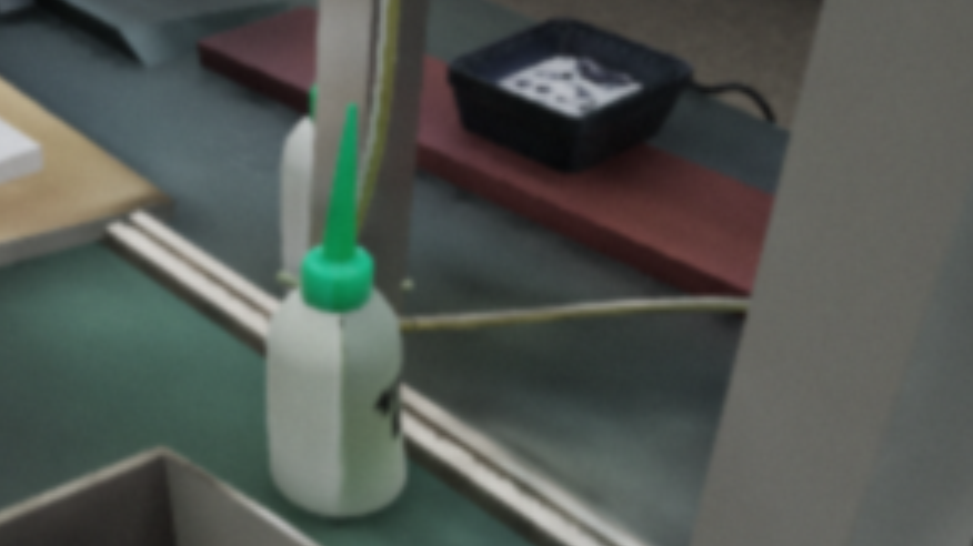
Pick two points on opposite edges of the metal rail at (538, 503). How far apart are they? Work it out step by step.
Physical size ≈ 2.9 cm
Edges: (516, 535), (553, 483)
Apparent size = √((553 − 516)² + (535 − 483)²) = 64 px
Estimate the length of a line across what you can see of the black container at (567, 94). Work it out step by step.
Physical size ≈ 12.6 cm
Edges: (463, 56), (659, 129)
Apparent size = √((659 − 463)² + (129 − 56)²) = 209 px
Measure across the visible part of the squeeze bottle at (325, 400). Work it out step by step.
Physical size ≈ 5.6 cm
Edges: (267, 404), (399, 397)
Apparent size = √((399 − 267)² + (404 − 397)²) = 132 px
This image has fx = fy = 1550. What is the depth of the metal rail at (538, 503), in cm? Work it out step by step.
Distance = focal length × physical size / apparent size = 1550 × 2.9 / 64 = 70.2 cm
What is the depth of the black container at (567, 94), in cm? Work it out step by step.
Distance = focal length × physical size / apparent size = 1550 × 12.6 / 209 = 93.4 cm
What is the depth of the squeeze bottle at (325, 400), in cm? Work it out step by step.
Distance = focal length × physical size / apparent size = 1550 × 5.6 / 132 = 65.8 cm
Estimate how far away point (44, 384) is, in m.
0.741
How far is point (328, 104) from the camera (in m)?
0.656
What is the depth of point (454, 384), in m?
0.765
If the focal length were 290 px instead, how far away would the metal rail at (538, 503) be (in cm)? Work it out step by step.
Distance = focal length × physical size / apparent size = 290 × 2.9 / 64 = 13.1 cm
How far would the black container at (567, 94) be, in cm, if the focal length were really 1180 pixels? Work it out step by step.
Distance = focal length × physical size / apparent size = 1180 × 12.6 / 209 = 71.1 cm
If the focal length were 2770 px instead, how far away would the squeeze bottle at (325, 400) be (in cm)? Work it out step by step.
Distance = focal length × physical size / apparent size = 2770 × 5.6 / 132 = 117.5 cm
